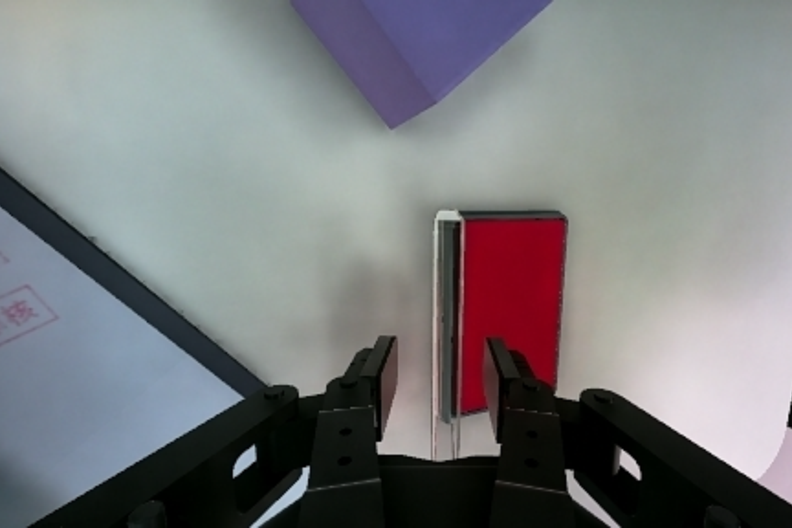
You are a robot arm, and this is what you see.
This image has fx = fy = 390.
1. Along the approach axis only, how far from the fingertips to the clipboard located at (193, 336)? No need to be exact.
3 centimeters
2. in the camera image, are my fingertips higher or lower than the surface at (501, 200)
Lower
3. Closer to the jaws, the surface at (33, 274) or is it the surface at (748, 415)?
The surface at (33, 274)
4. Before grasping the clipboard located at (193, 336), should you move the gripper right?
No
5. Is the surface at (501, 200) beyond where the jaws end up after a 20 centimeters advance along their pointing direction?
No
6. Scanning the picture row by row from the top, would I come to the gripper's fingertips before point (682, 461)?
Yes
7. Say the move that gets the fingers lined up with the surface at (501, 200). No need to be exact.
Right by 3 centimeters, up by 6 centimeters
